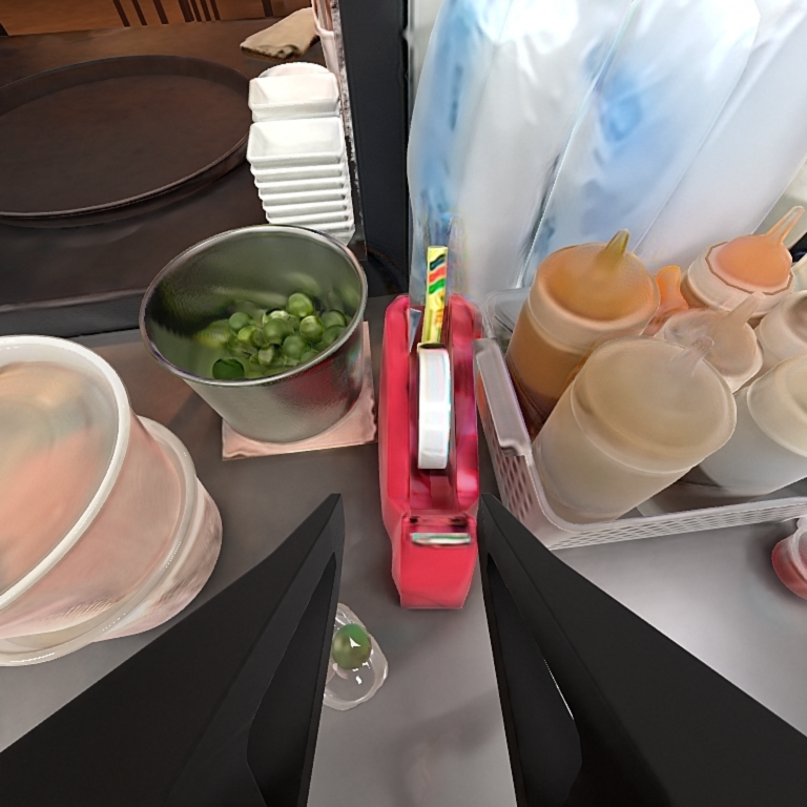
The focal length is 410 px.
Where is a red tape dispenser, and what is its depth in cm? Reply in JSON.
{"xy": [414, 384], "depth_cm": 34.0}
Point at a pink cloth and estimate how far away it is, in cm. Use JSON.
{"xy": [357, 428], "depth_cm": 35.3}
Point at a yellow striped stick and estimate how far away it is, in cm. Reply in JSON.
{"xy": [433, 306], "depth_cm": 29.9}
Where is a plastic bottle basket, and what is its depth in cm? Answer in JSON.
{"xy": [492, 400], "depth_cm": 23.1}
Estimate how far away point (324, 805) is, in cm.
23.0
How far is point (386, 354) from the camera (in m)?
0.292
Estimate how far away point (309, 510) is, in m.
0.318
